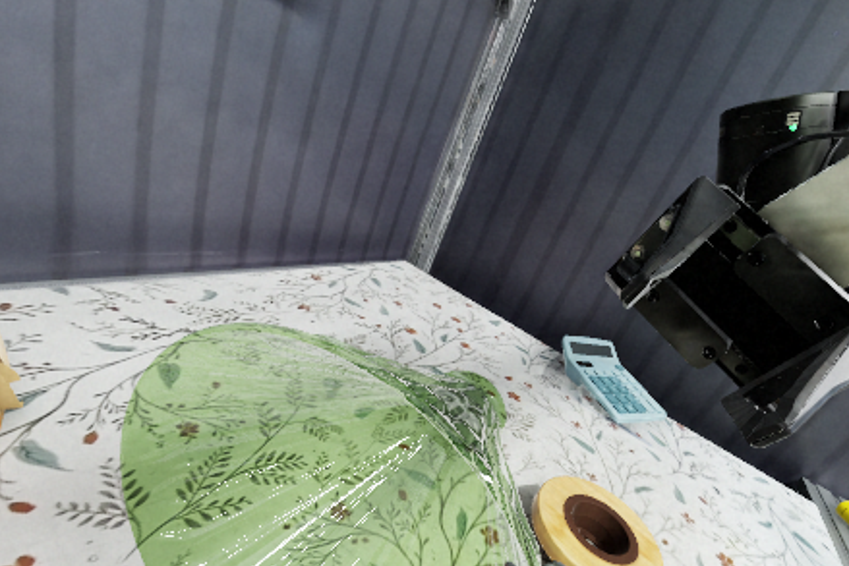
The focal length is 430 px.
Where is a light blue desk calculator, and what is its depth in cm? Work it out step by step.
Location: (598, 369)
Edge pixels: (571, 336), (638, 422)
Size in pixels = √((638 - 571)² + (422 - 336)²) = 109 px
Real size ≈ 14.9 cm
Distance from the camera = focal length · real size / size in pixels = 430 · 14.9 / 109 = 58.8 cm
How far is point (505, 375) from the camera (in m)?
0.538
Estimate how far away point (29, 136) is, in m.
0.328
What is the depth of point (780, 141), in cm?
24.3
